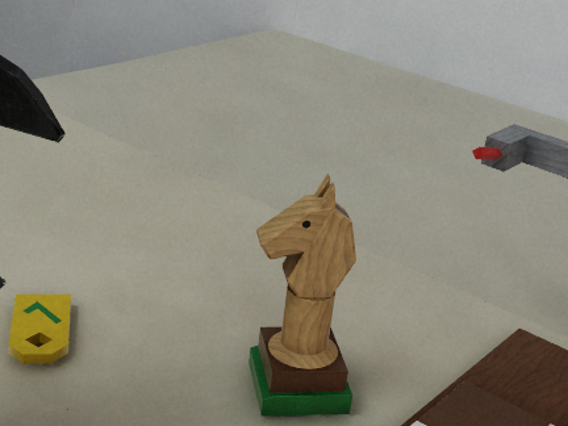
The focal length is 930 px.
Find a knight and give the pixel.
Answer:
(310,358)

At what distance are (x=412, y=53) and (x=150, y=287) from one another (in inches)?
23.43

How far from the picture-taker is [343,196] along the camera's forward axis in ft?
2.330

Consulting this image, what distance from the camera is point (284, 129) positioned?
828 mm

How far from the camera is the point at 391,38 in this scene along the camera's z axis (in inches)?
42.29

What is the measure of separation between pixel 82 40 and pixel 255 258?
2.965 ft

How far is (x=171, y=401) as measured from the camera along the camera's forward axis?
1.524 ft

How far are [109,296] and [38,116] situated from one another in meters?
0.205

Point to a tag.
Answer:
(54, 320)

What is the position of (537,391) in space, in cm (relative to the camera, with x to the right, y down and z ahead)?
(13.4, 9.4, 49.3)

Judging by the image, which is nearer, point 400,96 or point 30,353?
point 30,353

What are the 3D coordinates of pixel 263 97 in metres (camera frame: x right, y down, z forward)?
(-0.020, -0.111, 0.901)

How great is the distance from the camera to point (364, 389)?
1.608 ft

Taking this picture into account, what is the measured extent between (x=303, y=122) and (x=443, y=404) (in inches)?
16.99

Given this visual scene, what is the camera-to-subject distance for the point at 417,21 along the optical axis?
104.6 centimetres

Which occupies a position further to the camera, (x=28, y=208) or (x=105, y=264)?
(x=28, y=208)

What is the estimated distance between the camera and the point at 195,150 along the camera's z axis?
2.495 ft

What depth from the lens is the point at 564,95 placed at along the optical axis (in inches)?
37.91

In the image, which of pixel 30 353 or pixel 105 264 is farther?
pixel 105 264
